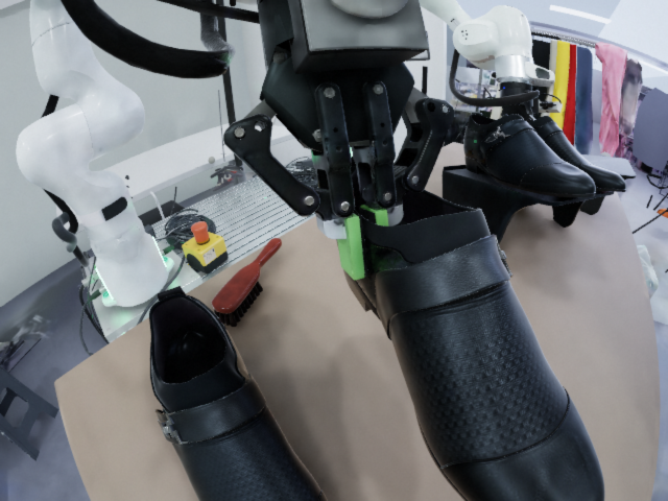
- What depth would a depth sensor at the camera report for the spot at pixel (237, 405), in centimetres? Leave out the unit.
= 16.2
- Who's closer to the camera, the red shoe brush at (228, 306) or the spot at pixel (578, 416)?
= spot at pixel (578, 416)
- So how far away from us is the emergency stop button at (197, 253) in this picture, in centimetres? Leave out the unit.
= 59.8
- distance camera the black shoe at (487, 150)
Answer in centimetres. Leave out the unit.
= 40.4
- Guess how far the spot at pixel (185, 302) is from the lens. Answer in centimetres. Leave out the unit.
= 24.7
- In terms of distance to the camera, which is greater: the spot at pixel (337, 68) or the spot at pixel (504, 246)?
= spot at pixel (504, 246)
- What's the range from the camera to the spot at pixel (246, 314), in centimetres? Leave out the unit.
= 34.8
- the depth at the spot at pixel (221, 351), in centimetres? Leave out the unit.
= 25.5
